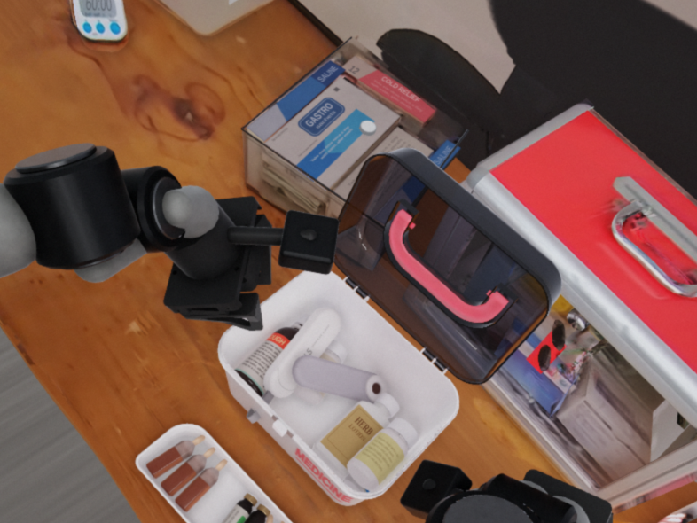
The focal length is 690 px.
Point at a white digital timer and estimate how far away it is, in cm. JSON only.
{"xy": [98, 25], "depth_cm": 97.5}
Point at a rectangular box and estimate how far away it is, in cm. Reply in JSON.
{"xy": [257, 163], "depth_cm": 84.4}
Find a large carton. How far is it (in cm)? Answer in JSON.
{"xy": [326, 148], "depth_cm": 82.0}
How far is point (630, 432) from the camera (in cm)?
69.7
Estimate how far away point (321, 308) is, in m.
0.763
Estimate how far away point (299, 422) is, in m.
0.756
